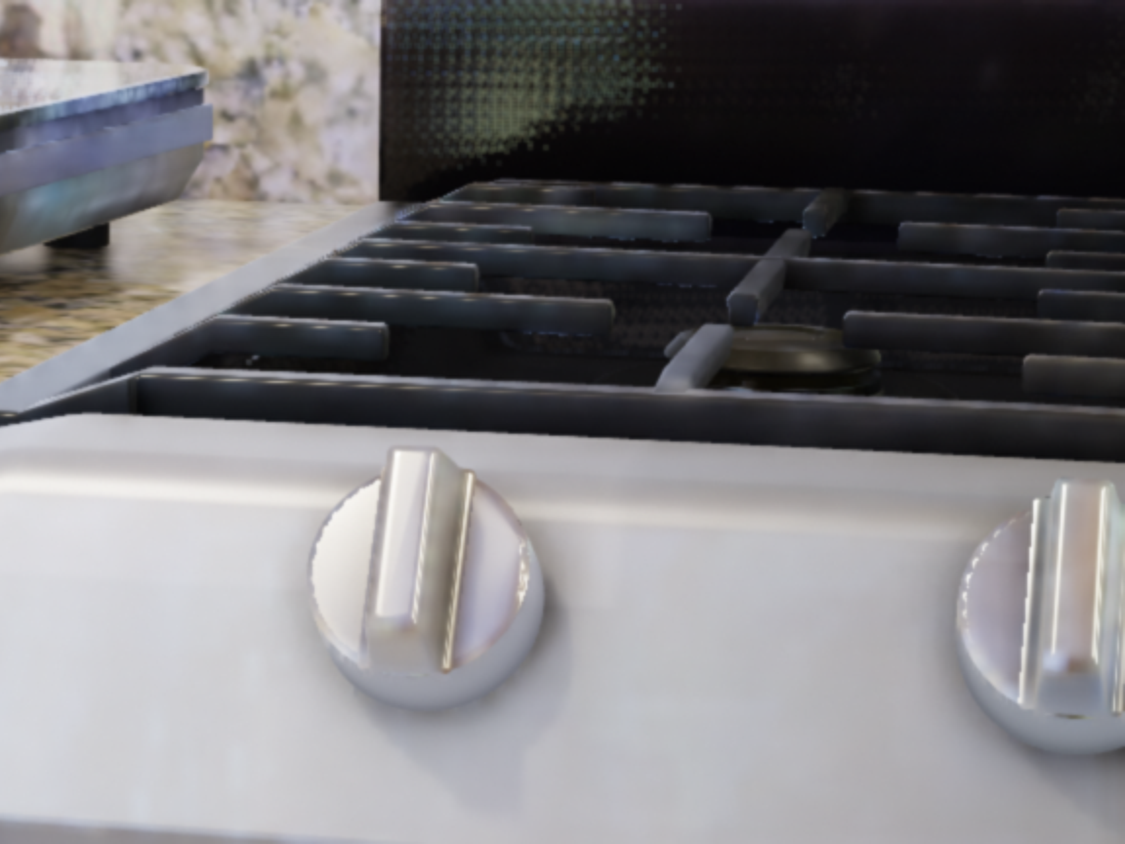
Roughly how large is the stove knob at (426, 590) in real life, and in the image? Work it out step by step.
Real size ≈ 4.7 cm
Edges: (336, 506), (513, 671)
Apparent size = sqrt((513 - 336)^2 + (671 - 506)^2) = 242 px
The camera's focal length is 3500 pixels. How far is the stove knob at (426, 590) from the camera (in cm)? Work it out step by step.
Depth = focal length * real size / apparent size = 3500 * 4.7 / 242 = 68.0 cm
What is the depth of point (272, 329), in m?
0.833
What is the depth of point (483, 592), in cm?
67.4
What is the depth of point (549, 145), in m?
1.232
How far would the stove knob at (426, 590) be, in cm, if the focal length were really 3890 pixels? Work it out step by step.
Depth = focal length * real size / apparent size = 3890 * 4.7 / 242 = 75.5 cm
